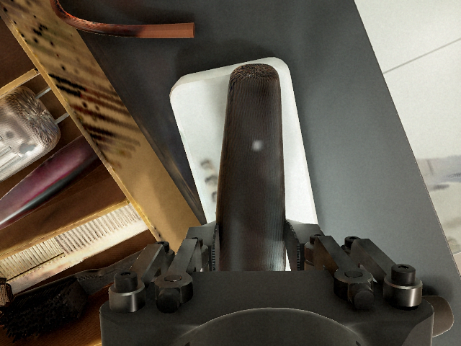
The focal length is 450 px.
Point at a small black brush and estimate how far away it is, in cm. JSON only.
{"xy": [50, 295], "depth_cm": 31.6}
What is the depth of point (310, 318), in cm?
9.6
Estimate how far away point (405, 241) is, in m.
0.29
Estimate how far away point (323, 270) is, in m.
0.15
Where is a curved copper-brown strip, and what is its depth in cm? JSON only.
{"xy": [127, 30], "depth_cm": 23.5}
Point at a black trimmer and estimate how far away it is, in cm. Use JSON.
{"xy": [247, 203], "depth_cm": 21.0}
